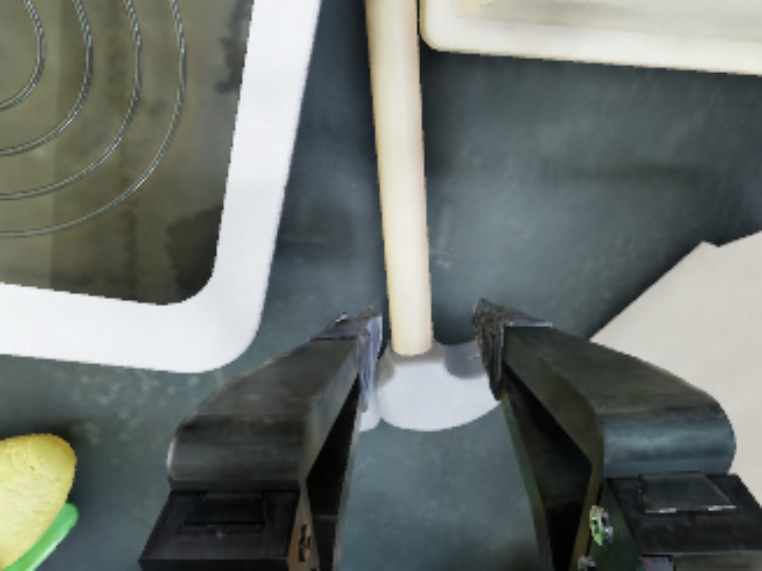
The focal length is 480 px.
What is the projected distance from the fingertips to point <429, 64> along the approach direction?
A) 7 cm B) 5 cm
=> B
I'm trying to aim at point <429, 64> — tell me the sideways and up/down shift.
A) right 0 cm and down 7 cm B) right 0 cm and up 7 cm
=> B
